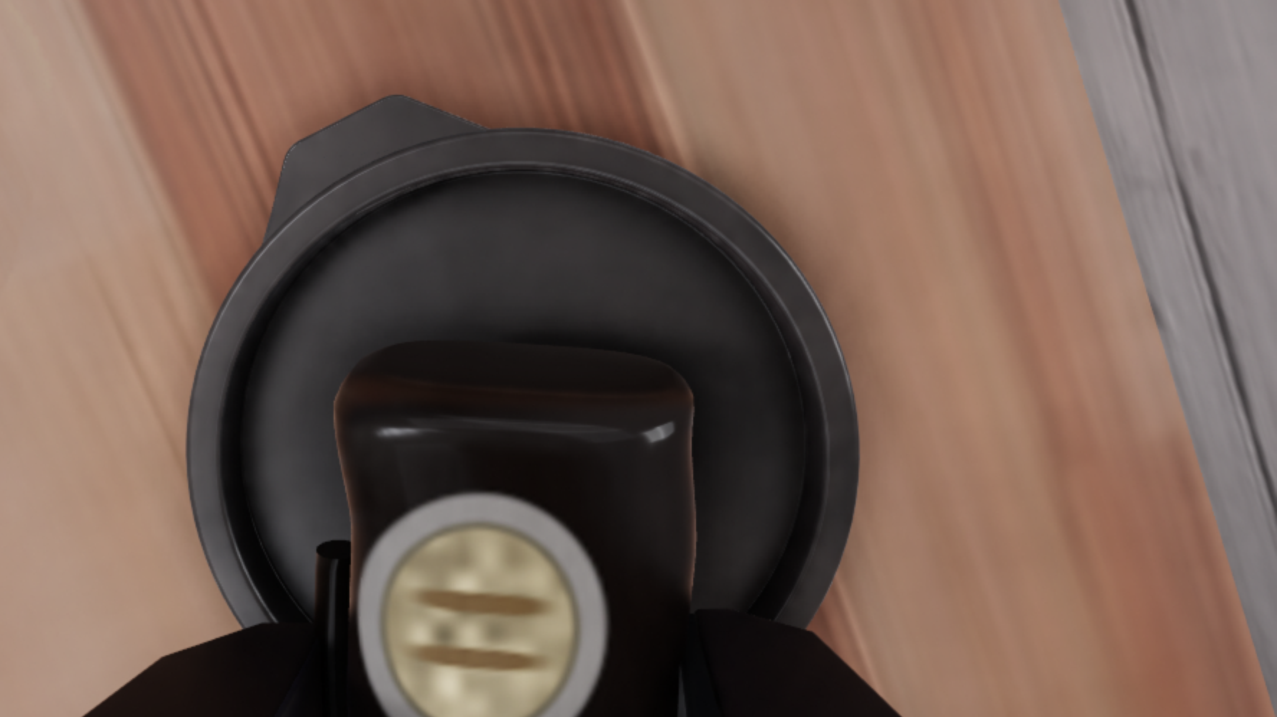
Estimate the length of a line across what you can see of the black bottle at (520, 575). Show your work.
True span ≈ 3.0 cm
Opposite edges: (315, 575), (692, 575)
Span in the image = 692 − 315 = 377 px
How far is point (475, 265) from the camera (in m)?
0.097
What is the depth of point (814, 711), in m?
0.064
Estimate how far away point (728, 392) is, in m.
0.099
